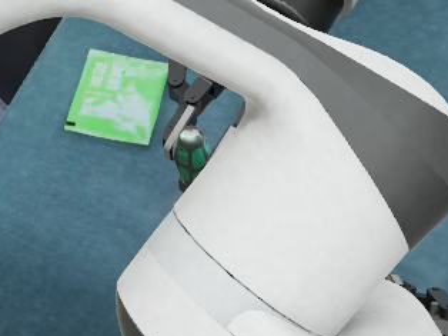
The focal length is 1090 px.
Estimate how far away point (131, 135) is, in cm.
110.2
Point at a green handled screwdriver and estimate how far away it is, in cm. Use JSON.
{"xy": [190, 157], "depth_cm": 76.7}
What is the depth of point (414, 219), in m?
0.465
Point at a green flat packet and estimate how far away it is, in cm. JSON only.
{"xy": [123, 92], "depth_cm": 112.1}
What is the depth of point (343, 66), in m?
0.448
